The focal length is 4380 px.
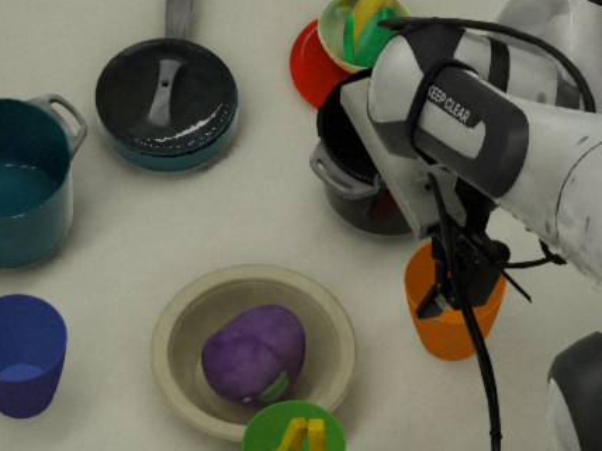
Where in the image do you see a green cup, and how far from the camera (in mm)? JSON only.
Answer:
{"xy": [255, 450], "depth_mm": 3289}

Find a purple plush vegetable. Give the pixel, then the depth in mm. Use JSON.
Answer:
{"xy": [266, 373], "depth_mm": 3316}

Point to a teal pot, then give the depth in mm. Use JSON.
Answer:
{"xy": [23, 176], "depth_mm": 3477}

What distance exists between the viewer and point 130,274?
342.9 centimetres

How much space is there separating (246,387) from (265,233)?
17.7cm

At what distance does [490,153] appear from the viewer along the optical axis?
9.338 feet

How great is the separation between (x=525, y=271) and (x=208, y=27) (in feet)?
1.13

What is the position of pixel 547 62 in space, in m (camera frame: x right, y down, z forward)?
(0.171, -0.113, 3.031)

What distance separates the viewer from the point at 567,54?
3.03 metres

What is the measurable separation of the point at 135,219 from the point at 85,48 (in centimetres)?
17.1

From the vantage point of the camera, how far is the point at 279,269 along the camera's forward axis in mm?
3384

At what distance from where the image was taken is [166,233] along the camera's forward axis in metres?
3.45

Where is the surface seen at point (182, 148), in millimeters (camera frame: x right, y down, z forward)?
(-94, -61, 3452)

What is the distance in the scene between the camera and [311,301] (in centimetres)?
337.4

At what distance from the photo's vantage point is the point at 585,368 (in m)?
2.66

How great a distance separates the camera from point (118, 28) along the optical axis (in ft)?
11.67
